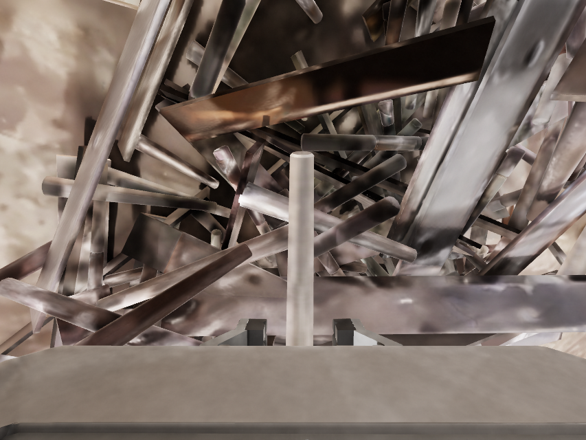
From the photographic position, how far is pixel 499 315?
0.688ft

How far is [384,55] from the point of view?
0.165 metres

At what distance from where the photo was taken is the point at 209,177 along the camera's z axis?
315 millimetres

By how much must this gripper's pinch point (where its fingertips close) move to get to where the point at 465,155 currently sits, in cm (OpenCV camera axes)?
(13.1, -11.3, 5.5)

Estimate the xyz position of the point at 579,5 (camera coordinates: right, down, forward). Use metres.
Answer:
(0.186, -0.139, 0.169)

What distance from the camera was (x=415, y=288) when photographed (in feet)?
0.712

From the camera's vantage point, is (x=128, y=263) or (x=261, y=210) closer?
(x=261, y=210)

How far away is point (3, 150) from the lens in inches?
10.54

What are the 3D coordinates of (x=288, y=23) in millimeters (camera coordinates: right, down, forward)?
(-4, -212, 284)

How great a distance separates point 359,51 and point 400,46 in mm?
185

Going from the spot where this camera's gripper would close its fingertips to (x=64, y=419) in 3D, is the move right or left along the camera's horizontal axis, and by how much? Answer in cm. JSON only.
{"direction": "left", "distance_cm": 5.9}

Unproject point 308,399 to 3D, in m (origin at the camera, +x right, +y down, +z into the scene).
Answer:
(0.004, 0.048, 0.071)

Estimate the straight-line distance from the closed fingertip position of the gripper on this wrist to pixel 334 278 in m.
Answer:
0.077

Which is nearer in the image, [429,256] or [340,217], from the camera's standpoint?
[429,256]

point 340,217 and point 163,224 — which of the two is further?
point 340,217

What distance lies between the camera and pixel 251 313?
0.209 m

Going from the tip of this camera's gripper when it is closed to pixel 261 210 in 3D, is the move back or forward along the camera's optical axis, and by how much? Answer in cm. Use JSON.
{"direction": "forward", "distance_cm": 7.1}

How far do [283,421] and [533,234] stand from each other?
28.0 cm

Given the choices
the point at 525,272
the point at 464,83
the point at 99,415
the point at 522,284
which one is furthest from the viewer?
the point at 525,272

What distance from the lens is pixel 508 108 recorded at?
19.4 centimetres

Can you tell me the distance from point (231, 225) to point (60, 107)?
217 millimetres

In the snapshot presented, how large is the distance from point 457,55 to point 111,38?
0.300m

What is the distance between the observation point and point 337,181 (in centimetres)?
25.5

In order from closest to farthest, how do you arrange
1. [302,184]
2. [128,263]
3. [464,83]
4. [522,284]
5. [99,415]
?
[99,415]
[302,184]
[464,83]
[522,284]
[128,263]

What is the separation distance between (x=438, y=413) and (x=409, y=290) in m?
0.163

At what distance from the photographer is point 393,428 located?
0.063m

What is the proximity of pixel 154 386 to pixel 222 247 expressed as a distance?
0.579 ft
